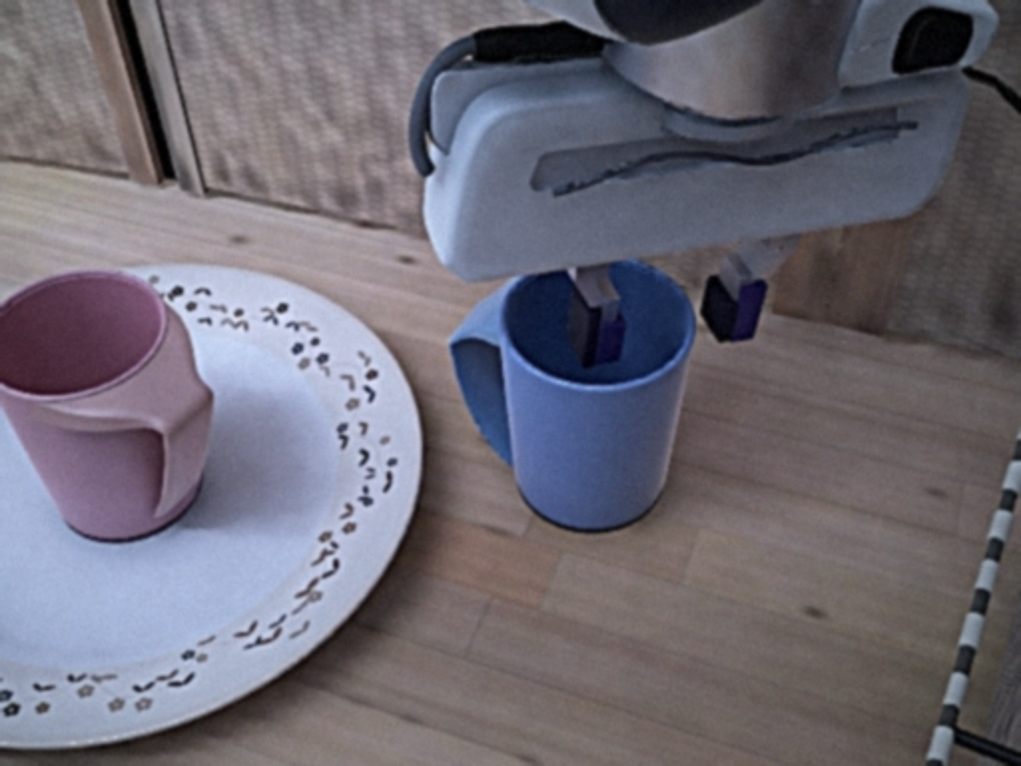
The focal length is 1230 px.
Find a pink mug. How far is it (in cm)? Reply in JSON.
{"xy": [70, 387], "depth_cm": 55.2}
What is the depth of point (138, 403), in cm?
47.4
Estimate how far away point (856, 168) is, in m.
0.46
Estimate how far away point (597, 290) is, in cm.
47.4
